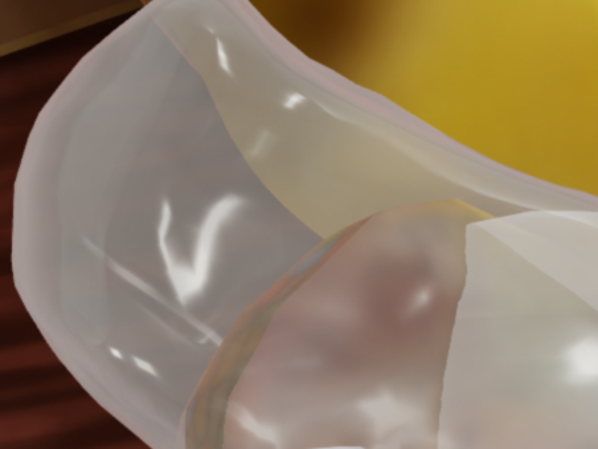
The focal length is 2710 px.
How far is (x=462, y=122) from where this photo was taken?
1.847ft

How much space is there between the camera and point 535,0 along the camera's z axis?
1.768 ft

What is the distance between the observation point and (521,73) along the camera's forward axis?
0.550m

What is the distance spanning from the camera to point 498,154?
56.1 centimetres

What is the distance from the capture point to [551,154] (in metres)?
0.555

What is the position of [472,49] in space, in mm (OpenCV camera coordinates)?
(36, -36, 553)

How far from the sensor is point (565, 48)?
0.542 metres

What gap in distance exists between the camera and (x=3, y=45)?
67.4 centimetres

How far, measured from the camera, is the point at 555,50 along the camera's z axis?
21.41 inches

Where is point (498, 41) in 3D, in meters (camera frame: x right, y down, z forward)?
(0.040, -0.037, 0.549)

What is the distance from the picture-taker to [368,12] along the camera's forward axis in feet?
1.856
